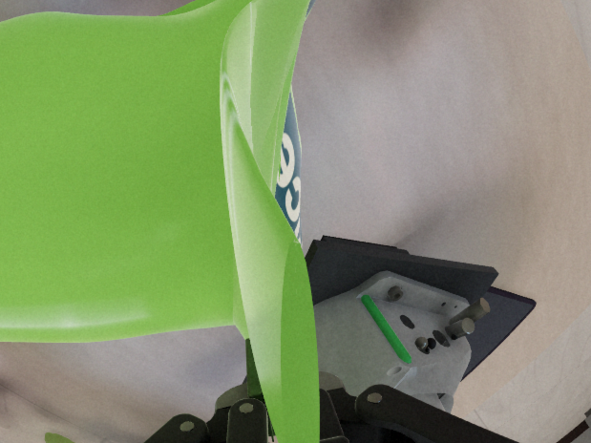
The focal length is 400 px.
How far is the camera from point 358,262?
0.326 m

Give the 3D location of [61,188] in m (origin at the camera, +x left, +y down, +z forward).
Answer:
(0.107, -0.015, 0.158)

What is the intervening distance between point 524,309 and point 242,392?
2.470ft

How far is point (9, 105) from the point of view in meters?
0.148

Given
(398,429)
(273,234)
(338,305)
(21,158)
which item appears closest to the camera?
(273,234)

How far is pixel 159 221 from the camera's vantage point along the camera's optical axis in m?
0.181

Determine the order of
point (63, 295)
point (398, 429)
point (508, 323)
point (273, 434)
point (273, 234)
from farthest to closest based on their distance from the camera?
point (508, 323) > point (63, 295) > point (273, 434) > point (398, 429) > point (273, 234)

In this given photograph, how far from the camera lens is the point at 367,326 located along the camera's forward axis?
31.4 centimetres

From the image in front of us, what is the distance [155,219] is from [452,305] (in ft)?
1.069

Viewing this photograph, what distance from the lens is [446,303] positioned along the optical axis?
384 millimetres

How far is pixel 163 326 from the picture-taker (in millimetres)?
235

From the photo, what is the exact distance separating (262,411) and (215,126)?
12.6cm

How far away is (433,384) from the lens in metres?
0.292

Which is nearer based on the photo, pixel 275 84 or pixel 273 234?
pixel 273 234

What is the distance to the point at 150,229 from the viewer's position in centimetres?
18.0

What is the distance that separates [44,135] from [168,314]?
0.123 m

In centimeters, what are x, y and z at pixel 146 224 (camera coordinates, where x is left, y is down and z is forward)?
(7.1, 0.2, 17.9)

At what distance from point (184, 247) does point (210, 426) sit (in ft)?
0.330

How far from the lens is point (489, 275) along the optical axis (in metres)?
0.397

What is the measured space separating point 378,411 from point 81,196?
0.496 feet

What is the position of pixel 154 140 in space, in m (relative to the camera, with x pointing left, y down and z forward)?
(0.065, -0.037, 0.172)

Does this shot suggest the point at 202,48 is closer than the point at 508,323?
Yes
